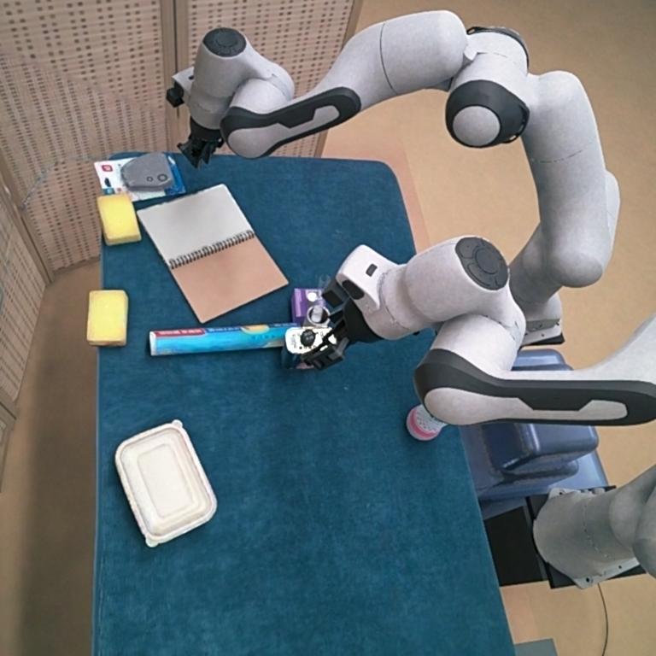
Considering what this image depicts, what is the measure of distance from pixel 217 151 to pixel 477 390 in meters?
1.46

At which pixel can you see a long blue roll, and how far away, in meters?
[266,339], 1.163 meters

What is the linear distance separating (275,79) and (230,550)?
0.82 meters

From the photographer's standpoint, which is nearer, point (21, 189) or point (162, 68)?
point (162, 68)

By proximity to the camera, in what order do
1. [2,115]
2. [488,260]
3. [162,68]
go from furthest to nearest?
[162,68]
[2,115]
[488,260]

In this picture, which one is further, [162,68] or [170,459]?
[162,68]

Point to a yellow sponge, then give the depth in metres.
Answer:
[113, 305], 1.137 metres

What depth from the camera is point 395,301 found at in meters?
0.71

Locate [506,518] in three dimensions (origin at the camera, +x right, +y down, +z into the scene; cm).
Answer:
(37.5, 39.9, 121.3)

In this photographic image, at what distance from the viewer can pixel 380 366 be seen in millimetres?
1230

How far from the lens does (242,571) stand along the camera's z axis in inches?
39.16

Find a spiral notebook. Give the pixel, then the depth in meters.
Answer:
(207, 229), 1.288 meters

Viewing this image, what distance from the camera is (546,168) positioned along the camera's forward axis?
92.3 cm

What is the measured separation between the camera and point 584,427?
4.069 ft

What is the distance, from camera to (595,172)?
925 mm

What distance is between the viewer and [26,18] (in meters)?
1.22

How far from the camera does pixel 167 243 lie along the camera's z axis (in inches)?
49.25

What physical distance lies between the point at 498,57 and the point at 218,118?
20.00 inches

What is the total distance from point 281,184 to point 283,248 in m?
0.19

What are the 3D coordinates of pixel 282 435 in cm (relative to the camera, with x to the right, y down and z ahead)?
(-8.8, 20.7, 111.8)
